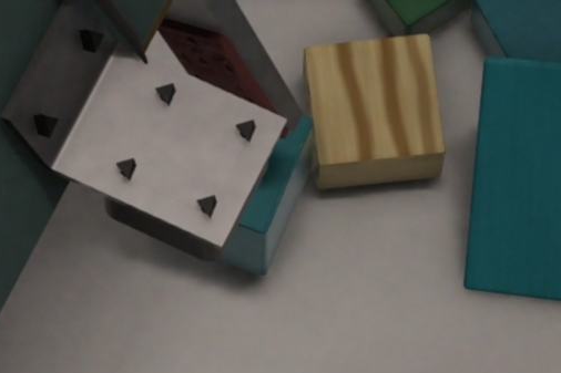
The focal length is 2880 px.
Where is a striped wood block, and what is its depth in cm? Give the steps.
Position in the image: (381, 95)
Endpoints: (366, 40), (381, 182)
Size in pixels = sqrt((381 - 366)^2 + (182 - 40)^2) = 143 px
Physical size ≈ 3.3 cm
Depth = focal length * physical size / size in pixels = 2880 * 3.3 / 143 = 66.5 cm
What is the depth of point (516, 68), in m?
0.631
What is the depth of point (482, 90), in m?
0.635
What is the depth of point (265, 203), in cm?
63.2
